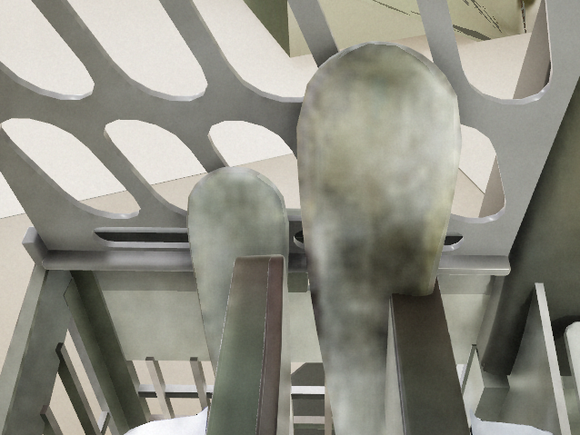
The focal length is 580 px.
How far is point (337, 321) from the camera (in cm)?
8.1
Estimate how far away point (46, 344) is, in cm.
11.2
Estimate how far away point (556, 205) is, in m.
0.107
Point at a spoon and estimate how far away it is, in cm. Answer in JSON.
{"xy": [409, 121], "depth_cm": 6.5}
